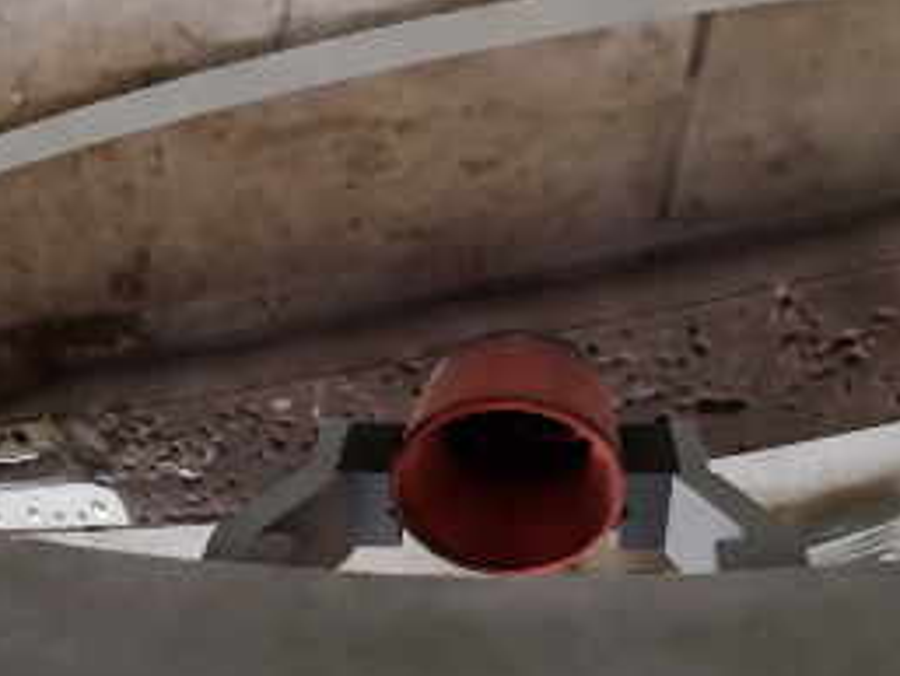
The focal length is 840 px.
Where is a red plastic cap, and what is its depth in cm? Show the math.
Location: (499, 457)
Opposite edges: (507, 329), (507, 573)
Size in pixels = 573 - 329 = 244 px
Physical size ≈ 4.5 cm
Depth = focal length * physical size / size in pixels = 840 * 4.5 / 244 = 15.5 cm
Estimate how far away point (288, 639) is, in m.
0.090
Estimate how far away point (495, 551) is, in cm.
14.8
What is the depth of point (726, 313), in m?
0.215
